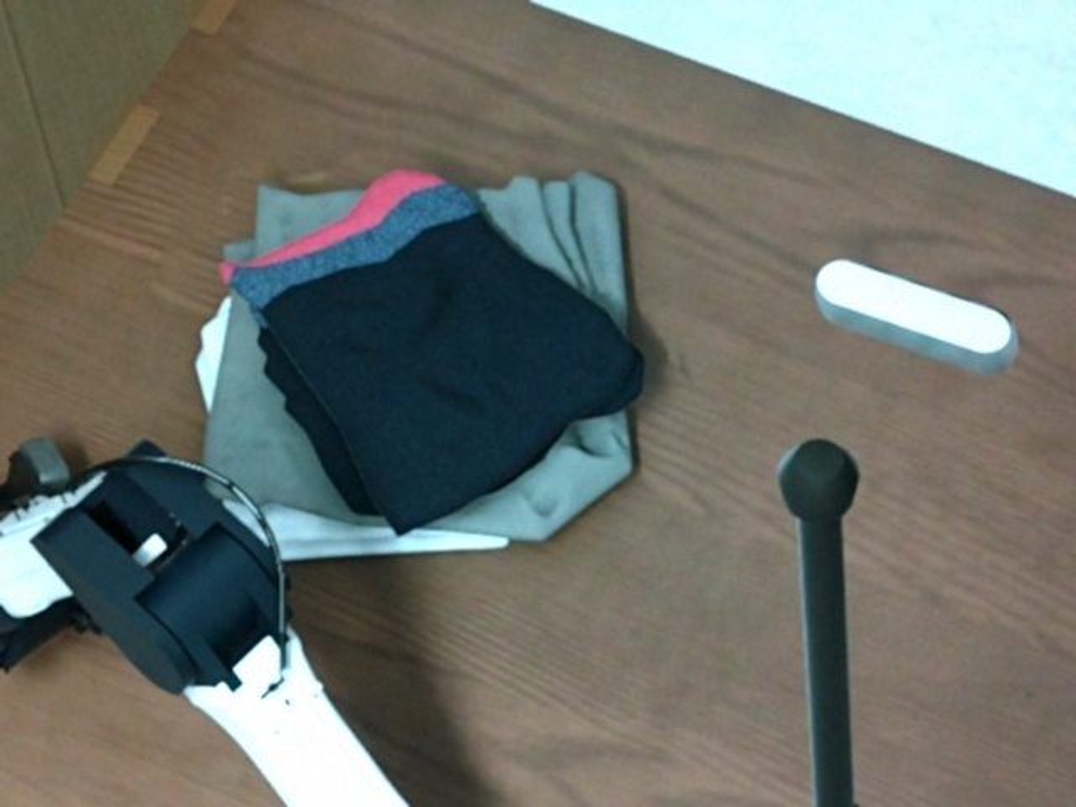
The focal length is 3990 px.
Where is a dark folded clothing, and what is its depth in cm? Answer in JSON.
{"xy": [456, 365], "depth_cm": 268.4}
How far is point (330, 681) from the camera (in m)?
2.664
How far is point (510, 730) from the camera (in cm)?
263.8
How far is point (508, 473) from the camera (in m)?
2.671
